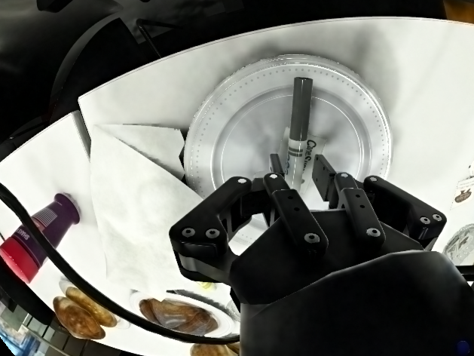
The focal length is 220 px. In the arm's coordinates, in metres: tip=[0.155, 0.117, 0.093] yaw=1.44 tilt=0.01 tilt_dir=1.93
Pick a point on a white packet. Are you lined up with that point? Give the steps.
White packet: at (469, 190)
Spot straight below the gripper: (293, 160)
Offset right in the picture ≈ 0.286 m
Offset up in the picture ≈ -0.050 m
Picture right, in the arm's axes = (cos(yaw), sin(yaw)) = (cos(1.44), sin(1.44)) = (0.130, 0.991)
Picture up, in the arm's axes = (-sin(yaw), cos(yaw)) = (-0.991, 0.130)
Move = offset right * picture right + offset up * picture up = 0.286 * (0.130, 0.991) + (-0.050) * (-0.991, 0.130) = (0.087, 0.277) m
Target = tip + move = (0.155, 0.117) + (0.087, 0.277) = (0.242, 0.394) m
Distance to move = sqrt(0.087^2 + 0.277^2) = 0.290 m
Lined up (within 0.02 m)? 0.290 >= 0.02, so no
